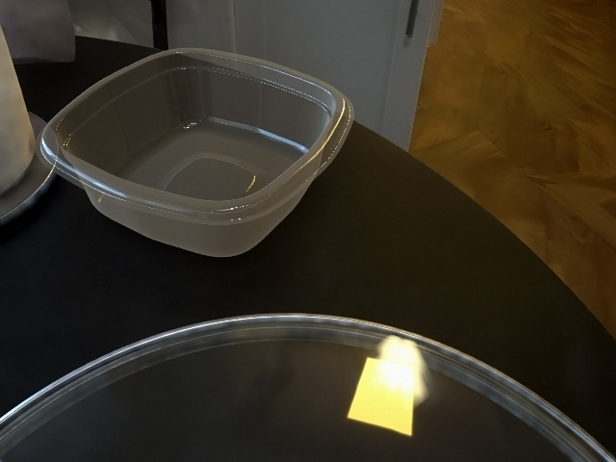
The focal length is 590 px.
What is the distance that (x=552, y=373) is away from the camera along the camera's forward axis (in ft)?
0.986

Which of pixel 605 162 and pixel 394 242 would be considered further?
pixel 605 162

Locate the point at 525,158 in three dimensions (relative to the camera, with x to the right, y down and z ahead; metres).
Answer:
(0.641, -0.215, 1.730)

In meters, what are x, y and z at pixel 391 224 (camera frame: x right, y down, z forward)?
(0.054, -0.004, 0.383)

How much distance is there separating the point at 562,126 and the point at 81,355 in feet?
6.104

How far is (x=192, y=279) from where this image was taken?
1.126 ft

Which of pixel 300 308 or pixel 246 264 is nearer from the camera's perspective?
pixel 300 308

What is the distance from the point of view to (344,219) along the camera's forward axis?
38.5 cm

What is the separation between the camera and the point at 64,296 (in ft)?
1.087

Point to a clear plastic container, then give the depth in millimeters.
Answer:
(221, 120), 457 millimeters

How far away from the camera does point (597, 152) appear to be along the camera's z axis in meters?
1.763

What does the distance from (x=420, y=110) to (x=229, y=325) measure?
177.5 centimetres

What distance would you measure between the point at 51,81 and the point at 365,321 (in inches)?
15.95

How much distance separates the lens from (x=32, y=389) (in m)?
0.287

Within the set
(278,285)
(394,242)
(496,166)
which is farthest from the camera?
(496,166)

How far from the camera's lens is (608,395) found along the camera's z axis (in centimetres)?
29.2

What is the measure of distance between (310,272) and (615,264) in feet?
4.262

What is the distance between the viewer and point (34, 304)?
327 mm
